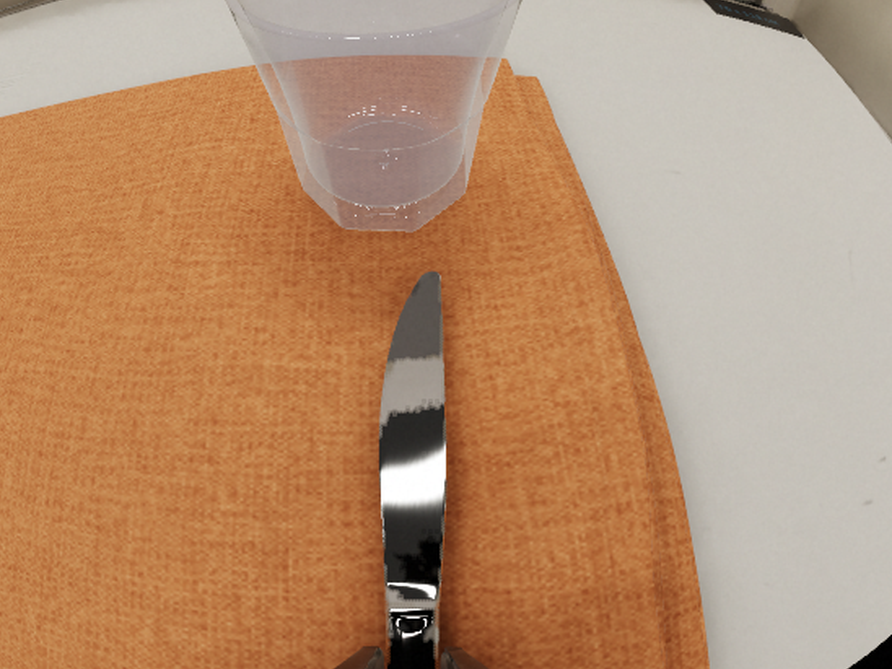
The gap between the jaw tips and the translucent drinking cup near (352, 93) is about 12.1 centimeters.
